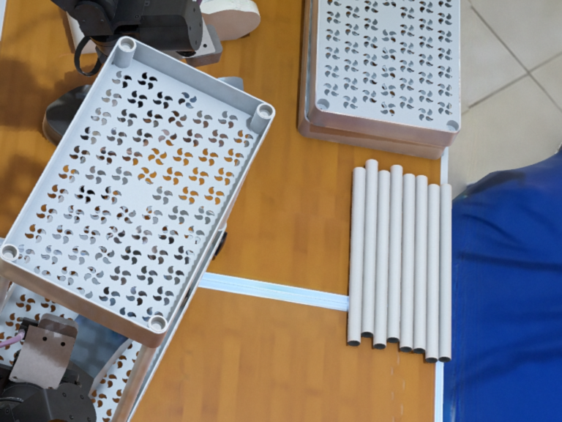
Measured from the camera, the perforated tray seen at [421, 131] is 9.3 ft away.
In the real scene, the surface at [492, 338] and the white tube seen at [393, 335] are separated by 1.9 ft, point to point.
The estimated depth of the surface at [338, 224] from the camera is 9.2 ft.
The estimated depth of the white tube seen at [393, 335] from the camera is 8.9 ft.
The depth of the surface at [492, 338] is 10.7 ft.
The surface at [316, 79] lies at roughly 9.2 ft from the camera.
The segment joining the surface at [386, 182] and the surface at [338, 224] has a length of 0.3 ft.
